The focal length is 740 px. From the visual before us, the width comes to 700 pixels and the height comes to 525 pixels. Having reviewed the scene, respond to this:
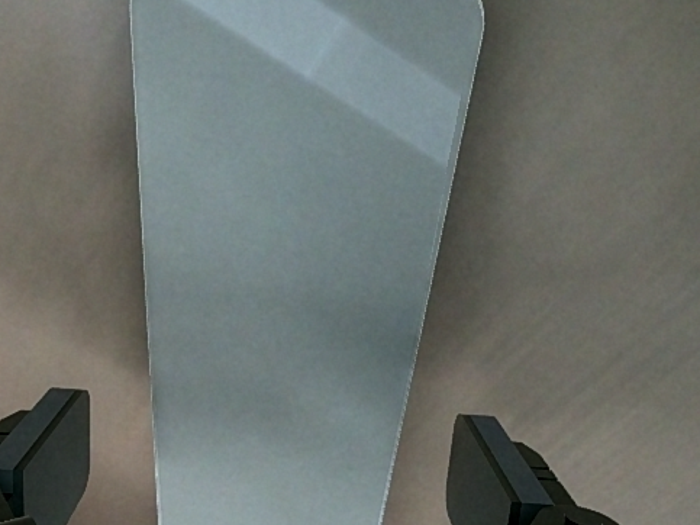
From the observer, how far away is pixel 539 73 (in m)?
0.14

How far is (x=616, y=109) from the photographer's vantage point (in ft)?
0.46

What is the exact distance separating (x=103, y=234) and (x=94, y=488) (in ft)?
0.26

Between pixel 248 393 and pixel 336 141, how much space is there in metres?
0.05

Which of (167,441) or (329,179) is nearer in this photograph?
(329,179)

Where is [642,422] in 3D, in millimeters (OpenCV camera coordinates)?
(70, 39, 183)

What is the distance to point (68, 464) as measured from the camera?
130 mm

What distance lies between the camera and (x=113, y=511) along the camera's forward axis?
0.20 m

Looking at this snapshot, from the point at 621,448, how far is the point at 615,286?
50 millimetres

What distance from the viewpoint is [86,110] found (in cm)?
13.6

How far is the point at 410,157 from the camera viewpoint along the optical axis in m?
0.12

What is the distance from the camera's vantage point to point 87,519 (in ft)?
0.65

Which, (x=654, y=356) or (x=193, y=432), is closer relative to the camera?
(x=193, y=432)

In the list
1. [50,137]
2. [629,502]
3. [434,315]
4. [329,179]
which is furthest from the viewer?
[629,502]

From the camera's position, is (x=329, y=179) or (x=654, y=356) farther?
(x=654, y=356)

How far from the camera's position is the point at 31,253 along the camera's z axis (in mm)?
151

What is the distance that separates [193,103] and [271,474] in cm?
8.0

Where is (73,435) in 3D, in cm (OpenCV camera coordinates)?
(-5.2, 3.2, 13.2)

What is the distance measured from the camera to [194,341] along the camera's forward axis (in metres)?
0.13

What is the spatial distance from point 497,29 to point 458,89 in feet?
0.09

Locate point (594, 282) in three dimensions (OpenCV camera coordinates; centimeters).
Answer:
(5.1, 0.4, 16.1)

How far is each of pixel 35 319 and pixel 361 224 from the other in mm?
85

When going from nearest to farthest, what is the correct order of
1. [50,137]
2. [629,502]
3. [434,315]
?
[50,137], [434,315], [629,502]
